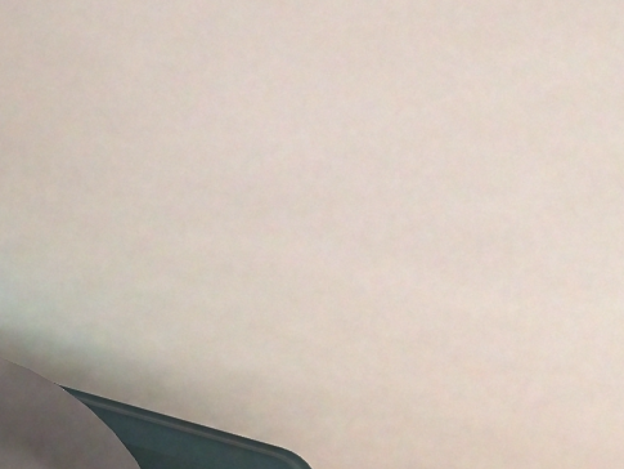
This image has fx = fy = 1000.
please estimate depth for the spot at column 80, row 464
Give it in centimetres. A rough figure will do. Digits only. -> 41
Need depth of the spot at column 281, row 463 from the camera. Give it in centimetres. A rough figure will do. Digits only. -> 48
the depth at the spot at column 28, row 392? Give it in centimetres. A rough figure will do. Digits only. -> 40
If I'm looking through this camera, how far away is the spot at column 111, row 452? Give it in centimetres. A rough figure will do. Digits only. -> 39
